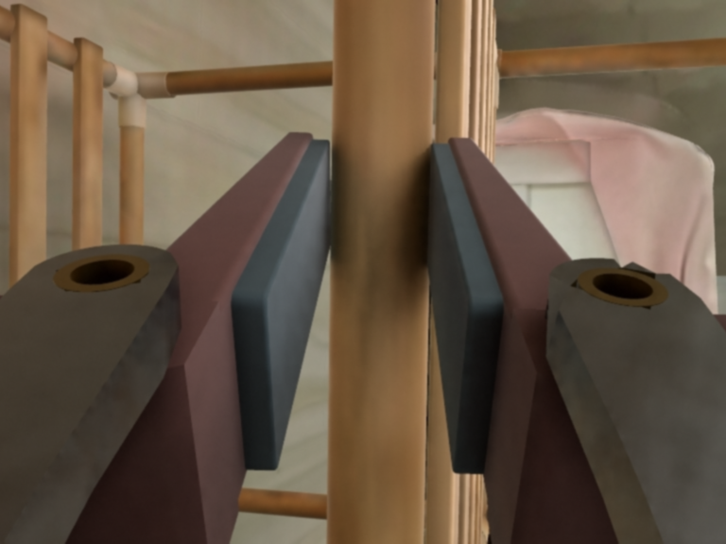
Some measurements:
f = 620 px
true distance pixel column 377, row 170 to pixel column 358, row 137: 6 millimeters
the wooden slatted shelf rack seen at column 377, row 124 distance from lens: 100 millimeters
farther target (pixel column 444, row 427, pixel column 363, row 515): Pixel column 444, row 427
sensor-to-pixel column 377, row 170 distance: 100 millimeters
